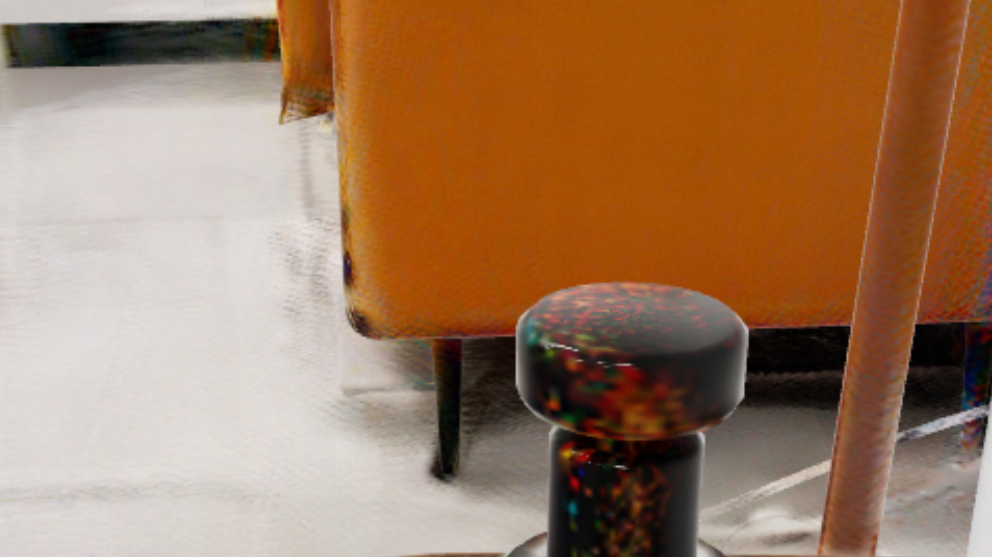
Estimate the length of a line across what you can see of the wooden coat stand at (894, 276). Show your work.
Actual size ≈ 3.1 cm
Edge pixels: (861, 271), (923, 282)
Size in pixels = √((923 − 861)² + (282 − 271)²) = 63 px
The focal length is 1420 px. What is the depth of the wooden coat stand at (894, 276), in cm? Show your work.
Depth = focal length × actual size ÷ size in pixels = 1420 × 3.1 ÷ 63 = 69.9 cm
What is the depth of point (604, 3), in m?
1.215
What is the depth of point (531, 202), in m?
1.285
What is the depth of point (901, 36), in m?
0.672
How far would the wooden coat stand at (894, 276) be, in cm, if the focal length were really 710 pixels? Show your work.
Depth = focal length × actual size ÷ size in pixels = 710 × 3.1 ÷ 63 = 34.9 cm
